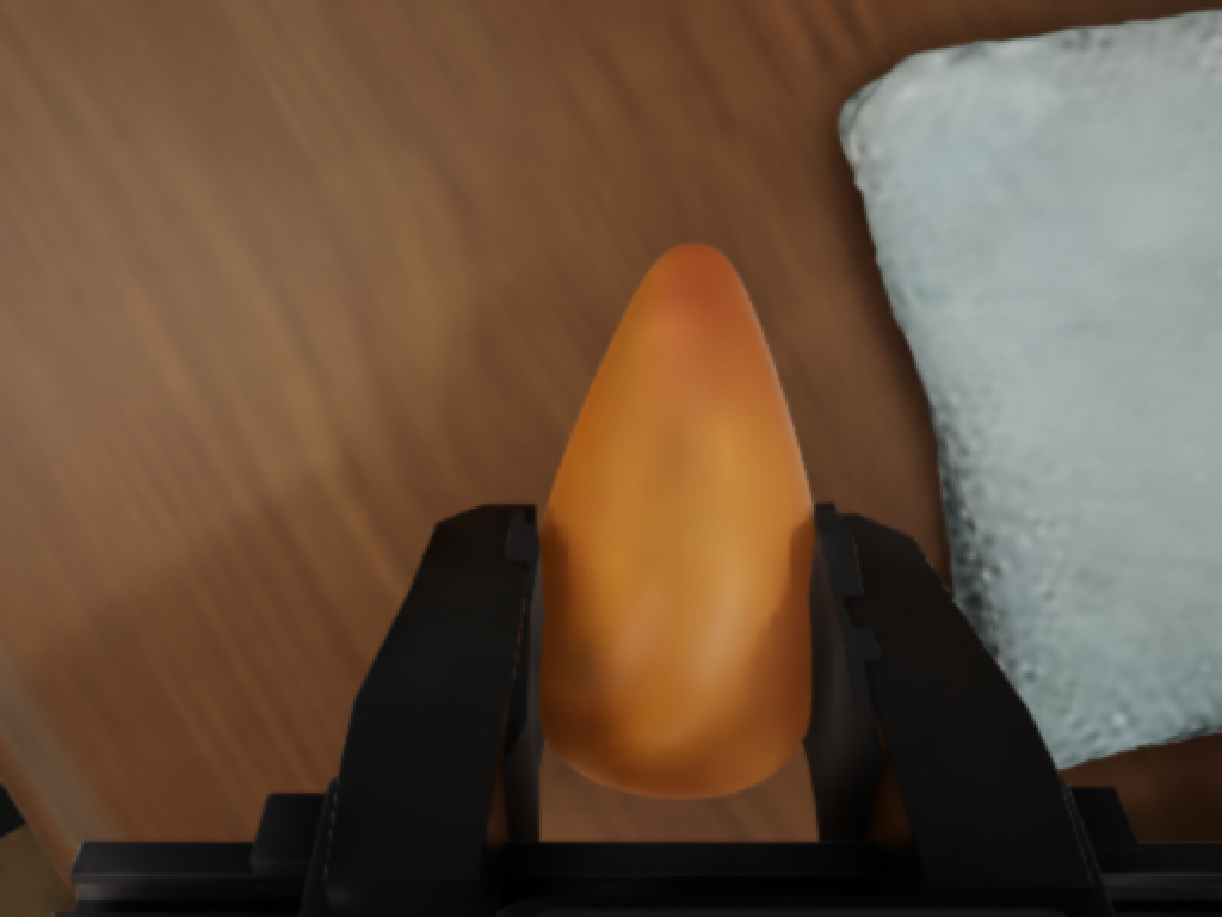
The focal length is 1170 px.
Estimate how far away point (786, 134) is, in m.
0.175
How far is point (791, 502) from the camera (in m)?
0.116
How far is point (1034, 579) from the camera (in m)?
0.172
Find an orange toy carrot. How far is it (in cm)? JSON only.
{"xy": [726, 660], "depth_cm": 10.9}
